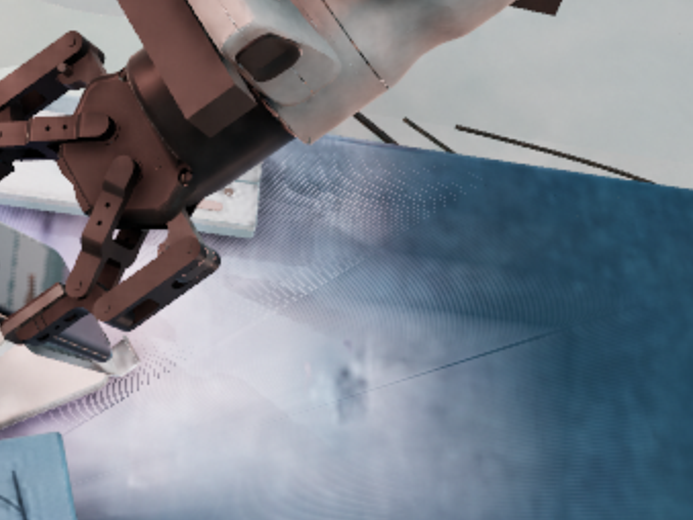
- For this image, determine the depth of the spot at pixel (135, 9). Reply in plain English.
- 66.6 centimetres.
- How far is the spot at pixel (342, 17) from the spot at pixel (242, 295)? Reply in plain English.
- ~27.1 centimetres
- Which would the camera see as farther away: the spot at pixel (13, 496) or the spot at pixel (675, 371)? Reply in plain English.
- The spot at pixel (675, 371) is the farther one.
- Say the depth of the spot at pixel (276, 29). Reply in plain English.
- It's 65.1 centimetres away.
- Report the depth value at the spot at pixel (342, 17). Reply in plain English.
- Depth: 68.2 centimetres.
